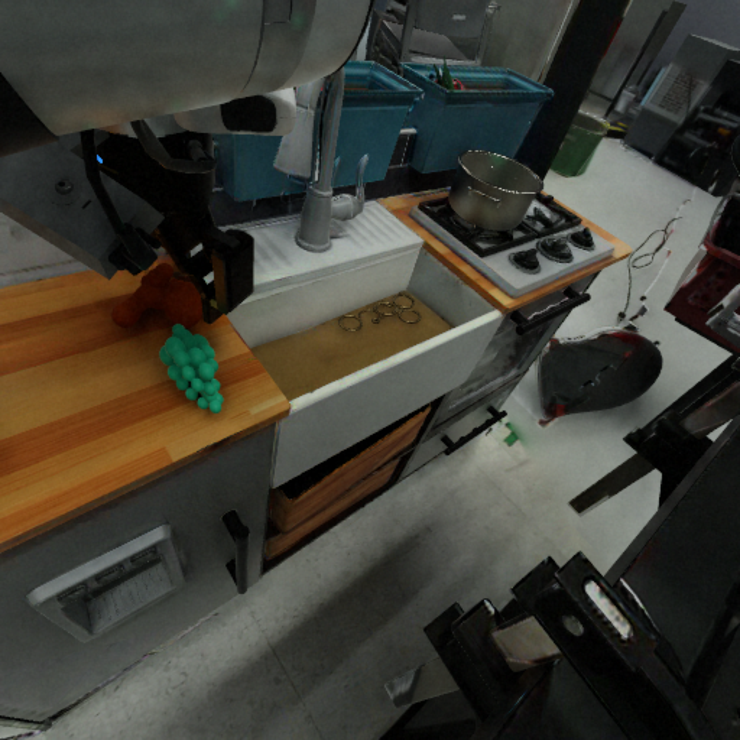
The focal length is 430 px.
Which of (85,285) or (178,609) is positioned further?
(178,609)

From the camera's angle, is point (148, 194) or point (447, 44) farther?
point (447, 44)

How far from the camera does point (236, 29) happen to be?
123mm

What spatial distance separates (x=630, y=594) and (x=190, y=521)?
37.9 cm

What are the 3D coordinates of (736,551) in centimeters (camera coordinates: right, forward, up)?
(19.0, 22.3, -9.4)

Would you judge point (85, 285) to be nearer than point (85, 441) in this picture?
No

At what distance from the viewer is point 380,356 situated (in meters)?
0.582

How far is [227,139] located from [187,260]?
0.199 meters

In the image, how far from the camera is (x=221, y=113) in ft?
0.761

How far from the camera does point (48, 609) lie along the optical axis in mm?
357

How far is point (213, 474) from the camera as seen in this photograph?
0.388 meters

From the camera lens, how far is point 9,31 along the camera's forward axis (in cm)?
9.1

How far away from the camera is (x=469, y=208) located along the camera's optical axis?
596 millimetres

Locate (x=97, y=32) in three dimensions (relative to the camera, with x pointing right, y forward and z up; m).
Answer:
(-0.064, 0.102, 0.080)

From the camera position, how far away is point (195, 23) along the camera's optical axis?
0.114 meters

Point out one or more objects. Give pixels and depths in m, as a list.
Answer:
- steel pot (499, 177): 0.660 m
- teal bumpy toy (191, 359): 0.349 m

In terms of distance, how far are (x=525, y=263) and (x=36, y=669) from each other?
29.43 inches

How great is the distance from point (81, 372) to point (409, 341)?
1.284ft
